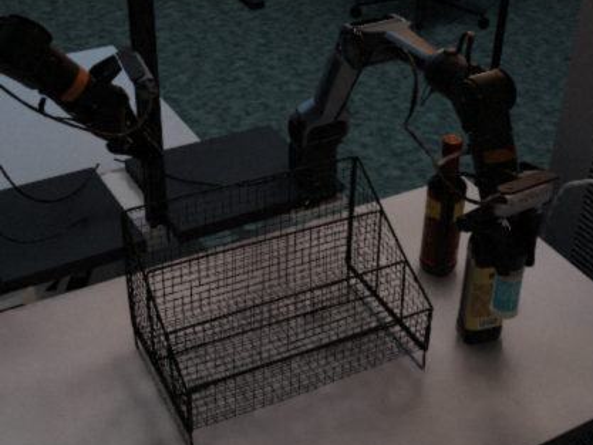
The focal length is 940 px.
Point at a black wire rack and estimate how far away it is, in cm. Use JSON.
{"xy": [177, 421], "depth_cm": 124.6}
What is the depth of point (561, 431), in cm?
127.6
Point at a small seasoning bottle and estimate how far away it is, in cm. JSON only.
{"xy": [508, 289], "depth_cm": 123.2}
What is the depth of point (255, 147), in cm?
178.5
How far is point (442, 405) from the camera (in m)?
1.30
